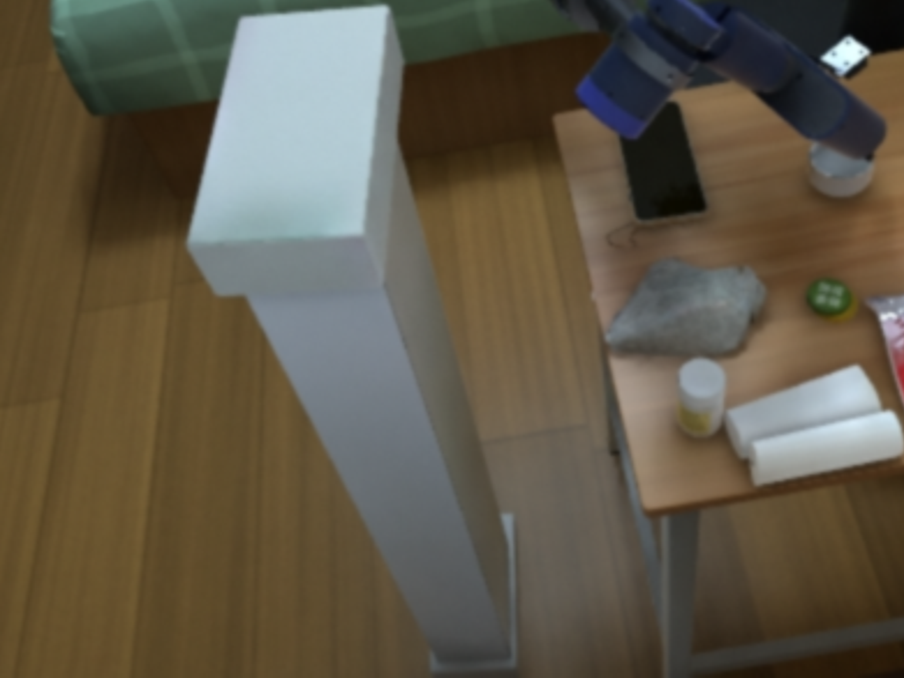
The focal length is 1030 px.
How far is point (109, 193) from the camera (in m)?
2.224
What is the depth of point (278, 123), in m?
0.762
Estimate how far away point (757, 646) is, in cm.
132.6
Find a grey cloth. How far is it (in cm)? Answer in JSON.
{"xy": [687, 318], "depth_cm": 92.6}
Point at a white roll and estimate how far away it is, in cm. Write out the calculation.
Pixel: (798, 454)
Edges: (751, 464), (901, 431)
Size in pixels = sqrt((901 - 751)^2 + (464 - 431)^2) = 154 px
Actual size ≈ 12.3 cm
Depth = focal length * actual size / size in pixels = 1030 * 12.3 / 154 = 82.3 cm
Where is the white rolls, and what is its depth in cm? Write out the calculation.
Pixel: (849, 399)
Edges: (728, 436), (873, 386)
Size in pixels = sqrt((873 - 728)^2 + (436 - 386)^2) = 153 px
Actual size ≈ 12.8 cm
Depth = focal length * actual size / size in pixels = 1030 * 12.8 / 153 = 86.2 cm
